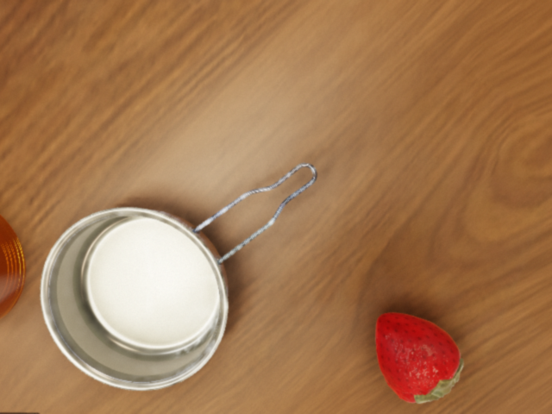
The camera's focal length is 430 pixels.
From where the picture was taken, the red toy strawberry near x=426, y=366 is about 19.8 cm away.
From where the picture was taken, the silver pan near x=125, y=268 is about 24.7 cm away.
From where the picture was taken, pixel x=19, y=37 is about 23.5 cm away.
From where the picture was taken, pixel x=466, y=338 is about 23.5 cm away.
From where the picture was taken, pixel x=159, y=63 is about 22.9 cm away.
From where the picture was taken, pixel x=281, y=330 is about 24.5 cm away.
